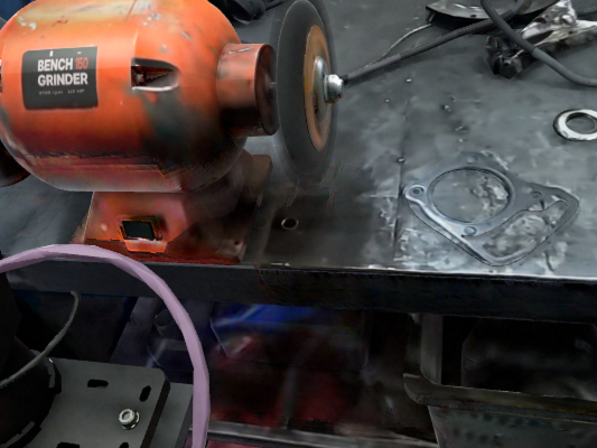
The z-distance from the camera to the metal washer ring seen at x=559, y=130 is 0.466 m.
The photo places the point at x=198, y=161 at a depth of 0.361 m.
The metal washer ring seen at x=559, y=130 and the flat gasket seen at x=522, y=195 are 0.084 m apart.
